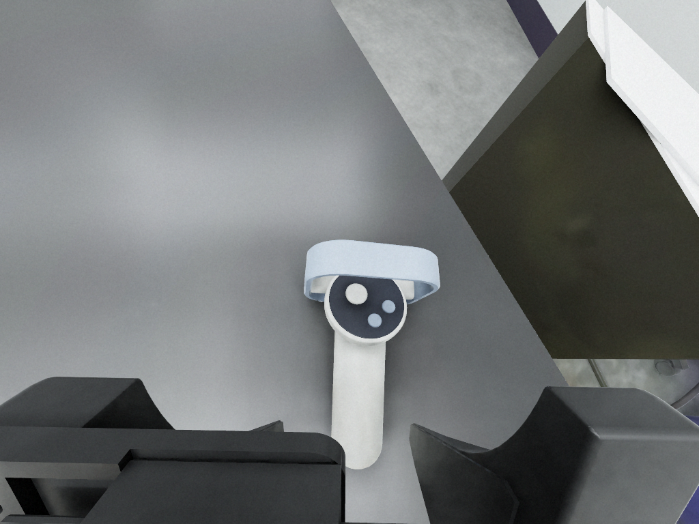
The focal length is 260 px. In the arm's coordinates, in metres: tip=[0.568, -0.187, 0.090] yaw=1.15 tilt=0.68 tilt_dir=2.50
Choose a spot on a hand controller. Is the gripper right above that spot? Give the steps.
Hand controller: at (367, 315)
Spot straight below the gripper: (341, 422)
Gap right in the image ≈ 0.013 m
Gap up in the image ≈ 0.062 m
Image right, in the arm's axes = (cos(yaw), sin(yaw)) = (cos(1.15), sin(1.15)) = (0.408, 0.913)
Image up, in the arm's axes = (-sin(yaw), cos(yaw)) = (-0.913, 0.408)
Move = gap right × image right + gap up × image up = 0.013 × (0.408, 0.913) + 0.062 × (-0.913, 0.408) = (-0.051, 0.037) m
New position = tip + move = (0.568, -0.187) + (-0.051, 0.037) = (0.517, -0.150) m
Length of the move = √((-0.051)² + 0.037²) = 0.063 m
Lined up (within 0.02 m)? 0.063 ≥ 0.02, so no
